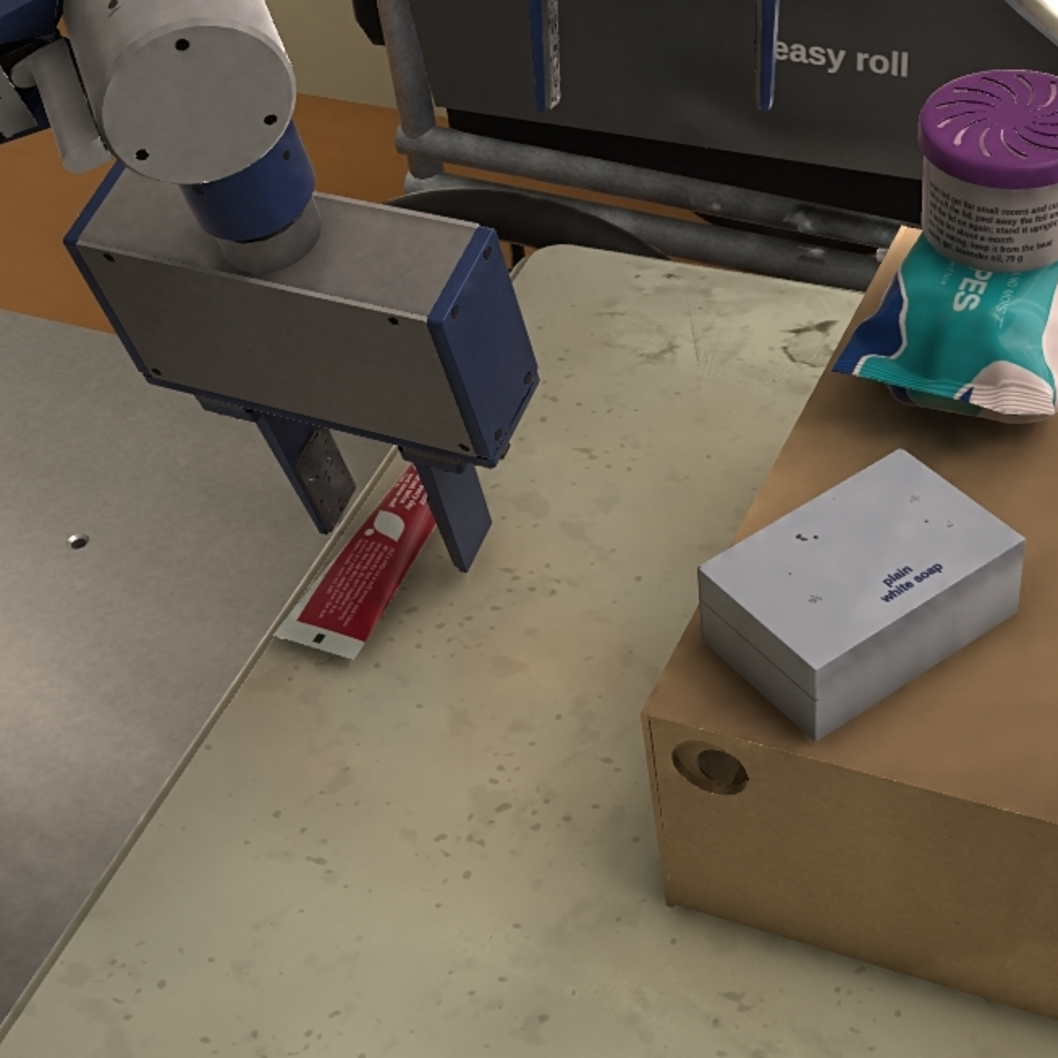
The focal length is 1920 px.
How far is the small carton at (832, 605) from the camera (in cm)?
61.0
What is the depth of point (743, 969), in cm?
66.3
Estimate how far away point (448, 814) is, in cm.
72.3
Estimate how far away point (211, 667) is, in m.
0.992
